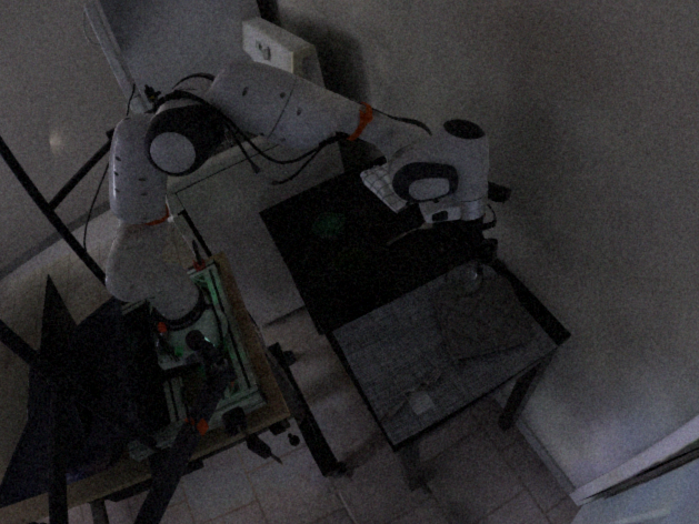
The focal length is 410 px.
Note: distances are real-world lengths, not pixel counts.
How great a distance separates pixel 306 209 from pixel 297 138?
29.40 inches

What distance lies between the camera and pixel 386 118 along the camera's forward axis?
0.715 m

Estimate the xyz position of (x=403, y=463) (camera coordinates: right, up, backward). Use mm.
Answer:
(136, -509, -949)

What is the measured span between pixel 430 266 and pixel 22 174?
3.645 feet

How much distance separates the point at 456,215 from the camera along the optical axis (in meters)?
0.735

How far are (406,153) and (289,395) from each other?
1.041 meters

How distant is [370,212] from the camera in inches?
49.89

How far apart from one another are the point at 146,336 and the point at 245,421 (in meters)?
0.400

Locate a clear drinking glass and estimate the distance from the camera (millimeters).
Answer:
[460,272], 869 millimeters

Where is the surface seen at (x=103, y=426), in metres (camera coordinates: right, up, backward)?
(-0.569, -0.376, -0.782)

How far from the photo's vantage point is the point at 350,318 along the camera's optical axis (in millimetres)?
1030

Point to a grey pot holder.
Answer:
[481,332]

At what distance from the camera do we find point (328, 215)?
1.240 meters

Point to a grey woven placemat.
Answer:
(386, 344)

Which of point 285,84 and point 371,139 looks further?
point 371,139

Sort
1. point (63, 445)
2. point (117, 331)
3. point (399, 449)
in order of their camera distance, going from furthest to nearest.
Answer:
point (117, 331) > point (399, 449) > point (63, 445)

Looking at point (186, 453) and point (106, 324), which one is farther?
point (106, 324)

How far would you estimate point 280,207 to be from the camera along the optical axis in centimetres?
136.4

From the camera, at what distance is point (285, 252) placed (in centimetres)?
122.1

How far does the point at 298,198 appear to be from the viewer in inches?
54.23
